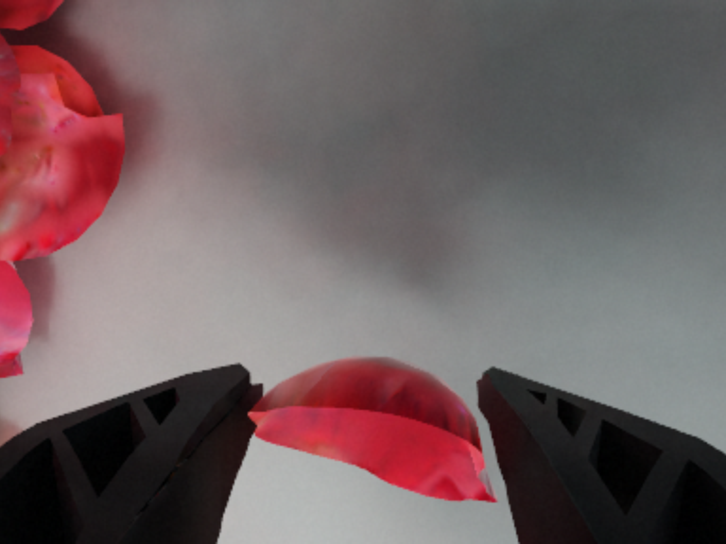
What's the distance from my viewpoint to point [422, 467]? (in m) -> Somewhere near 0.134 metres.
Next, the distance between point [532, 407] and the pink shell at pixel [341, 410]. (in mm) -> That's roughly 37 millimetres.
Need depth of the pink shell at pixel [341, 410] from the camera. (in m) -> It's 0.130 metres away.
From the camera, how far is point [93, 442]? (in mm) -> I'd say 98 millimetres.
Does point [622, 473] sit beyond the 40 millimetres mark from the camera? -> yes
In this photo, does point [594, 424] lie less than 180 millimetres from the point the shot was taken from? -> yes
